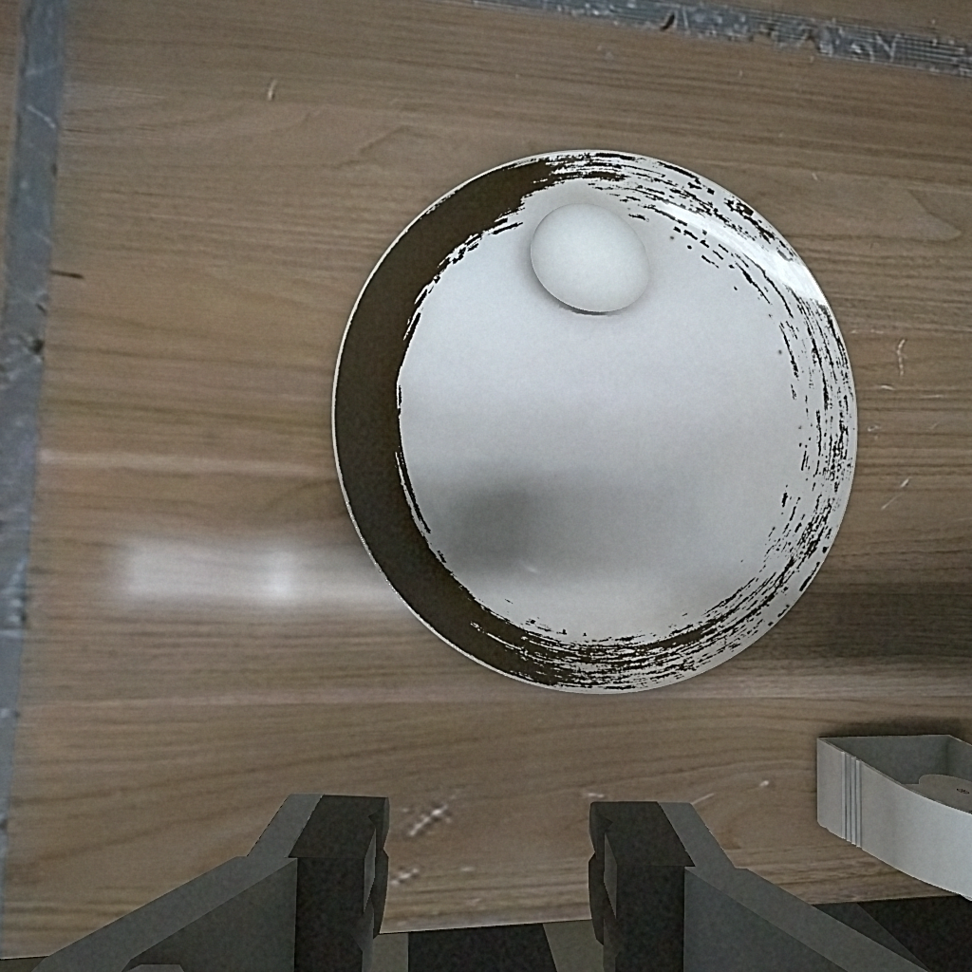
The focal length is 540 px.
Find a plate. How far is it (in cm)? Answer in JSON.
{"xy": [637, 535], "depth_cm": 27.4}
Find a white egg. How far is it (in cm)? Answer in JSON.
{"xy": [575, 249], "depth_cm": 23.1}
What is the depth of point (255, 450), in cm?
25.4
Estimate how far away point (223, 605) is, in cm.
25.0
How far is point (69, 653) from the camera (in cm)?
24.1
